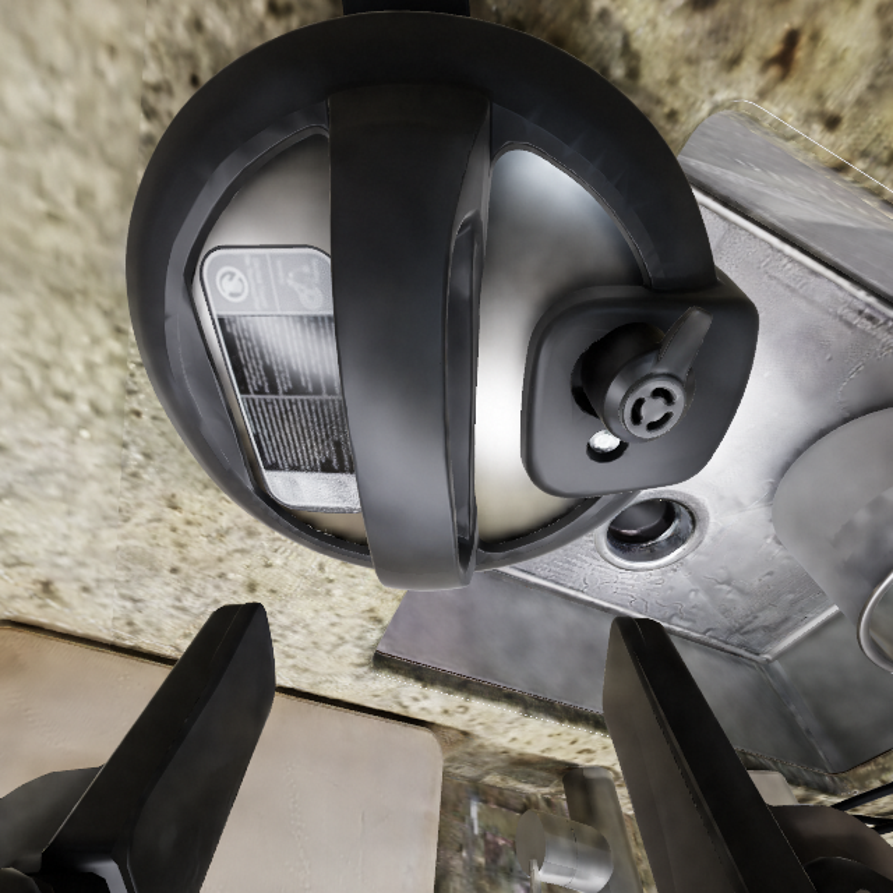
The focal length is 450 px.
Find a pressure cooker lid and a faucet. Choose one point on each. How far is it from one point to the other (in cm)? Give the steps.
Pressure cooker lid: pixel (338, 196), depth ~ 10.7 cm
Faucet: pixel (569, 853), depth ~ 35.6 cm
Difference across the image ~ 39.9 cm
Depth difference = 35.6 - 10.7 = 24.9 cm
Straight-line distance = sqrt(difference across the image**2 + depth difference**2) = sqrt(39.9**2 + 24.9**2) = 47.0 cm
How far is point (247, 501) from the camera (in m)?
0.20
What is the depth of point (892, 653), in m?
0.37
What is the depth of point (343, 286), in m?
0.11
